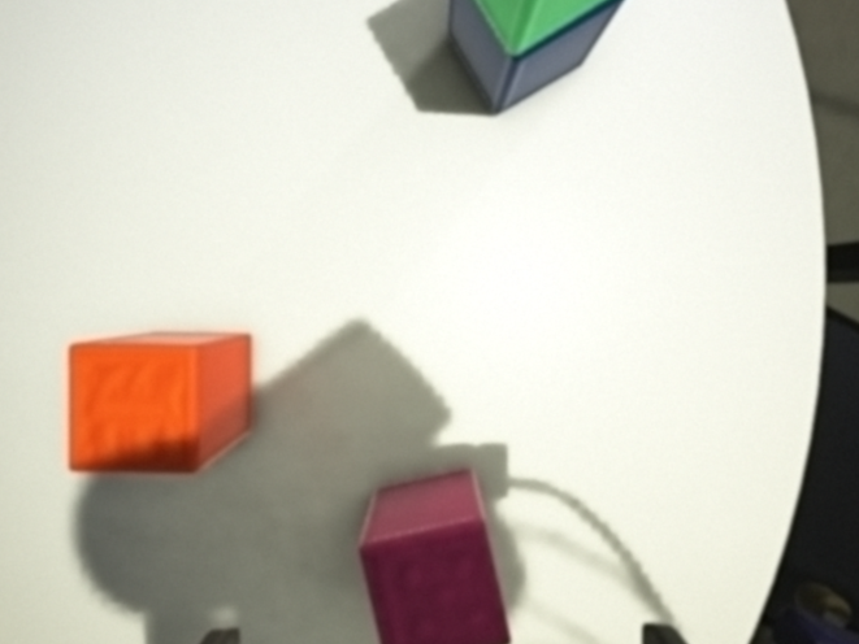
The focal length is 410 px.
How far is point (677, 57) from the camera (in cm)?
21.0
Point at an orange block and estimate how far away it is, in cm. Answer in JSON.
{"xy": [199, 381], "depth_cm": 16.4}
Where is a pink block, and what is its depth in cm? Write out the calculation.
Location: (452, 569)
Edge pixels: (365, 584), (493, 555)
Size in the image = sqrt((493 - 365)**2 + (584 - 555)**2) = 131 px
Actual size ~ 5.2 cm
Depth = focal length * actual size / size in the image = 410 * 5.2 / 131 = 16.3 cm
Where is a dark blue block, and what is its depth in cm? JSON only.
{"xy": [507, 77], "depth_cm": 17.4}
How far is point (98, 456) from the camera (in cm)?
16.3
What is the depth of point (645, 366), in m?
0.21
